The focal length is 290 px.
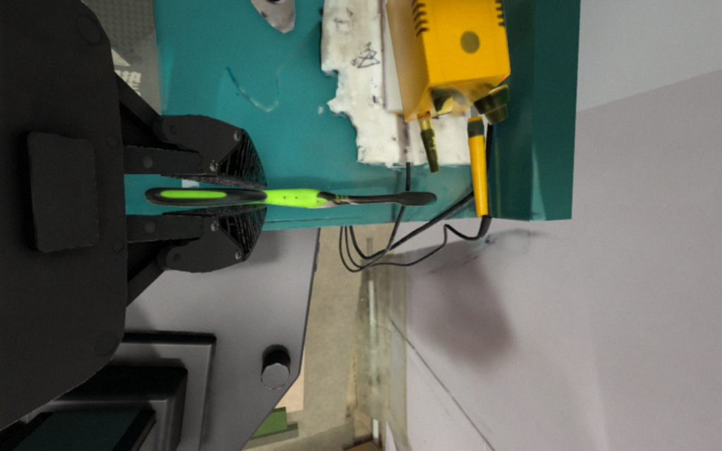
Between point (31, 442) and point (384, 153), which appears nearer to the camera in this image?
point (384, 153)

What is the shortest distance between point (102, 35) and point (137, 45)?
16.7 centimetres

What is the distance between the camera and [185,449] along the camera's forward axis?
1.745ft

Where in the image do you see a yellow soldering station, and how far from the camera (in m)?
(455,74), 0.180 m

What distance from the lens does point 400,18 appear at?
0.193m

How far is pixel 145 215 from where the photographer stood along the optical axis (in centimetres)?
9.2

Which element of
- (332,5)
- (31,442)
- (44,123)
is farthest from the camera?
(31,442)

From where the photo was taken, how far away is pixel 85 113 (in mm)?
60

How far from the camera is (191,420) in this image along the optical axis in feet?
1.738

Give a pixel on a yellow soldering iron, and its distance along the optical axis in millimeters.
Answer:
(479, 153), 228 millimeters

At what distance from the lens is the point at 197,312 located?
21.39 inches

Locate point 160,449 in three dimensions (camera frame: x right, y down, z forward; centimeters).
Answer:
(-30.5, 34.1, 44.8)

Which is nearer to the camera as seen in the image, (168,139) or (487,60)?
(168,139)

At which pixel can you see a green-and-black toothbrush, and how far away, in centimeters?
(419, 200), 20.7 centimeters

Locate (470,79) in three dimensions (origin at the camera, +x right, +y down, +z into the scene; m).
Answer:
(0.068, -0.091, 0.182)

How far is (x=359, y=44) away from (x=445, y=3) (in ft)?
0.207

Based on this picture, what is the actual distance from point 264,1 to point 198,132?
5.69 inches

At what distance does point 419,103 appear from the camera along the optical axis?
0.644ft

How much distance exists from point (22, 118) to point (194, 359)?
58.6cm

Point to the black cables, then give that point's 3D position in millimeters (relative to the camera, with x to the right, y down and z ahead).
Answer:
(398, 222), at (29, -2, 231)

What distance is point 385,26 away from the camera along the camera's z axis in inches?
8.42
